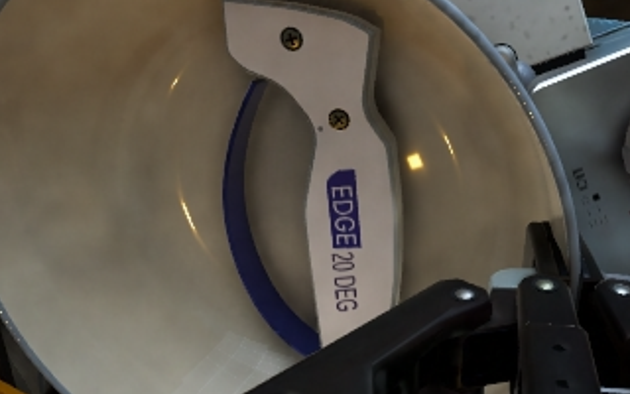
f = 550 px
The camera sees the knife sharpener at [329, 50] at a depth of 17.7 centimetres.
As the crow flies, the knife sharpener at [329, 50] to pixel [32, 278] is 12.2 centimetres.
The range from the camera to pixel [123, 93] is 21.3 centimetres.
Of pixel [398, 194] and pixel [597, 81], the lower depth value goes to pixel [398, 194].
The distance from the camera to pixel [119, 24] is 18.9 centimetres.
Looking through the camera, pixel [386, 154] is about 18.3 centimetres away.
